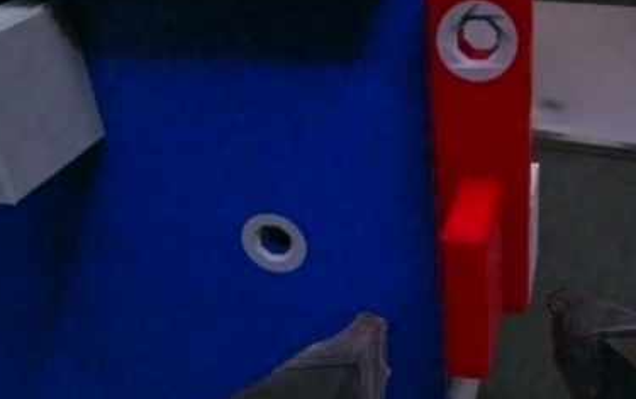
Distance of the spot at pixel (326, 301) from the lens?
Answer:
18.8 cm
What depth would a depth sensor at the camera report for the spot at pixel (216, 333)?
Answer:
20.3 cm
Find the depth of the spot at pixel (438, 214).
Answer:
15.9 cm
Check the photo: how much farther is the spot at pixel (119, 248) than the spot at pixel (494, 172)?
Answer:
4.9 cm
What distance is there between the spot at pixel (216, 333) and the spot at pixel (119, 248)?
Answer:
3.0 cm
Estimate the distance that separates the spot at pixel (212, 33) and the spot at pixel (438, 214).
Answer:
5.6 cm
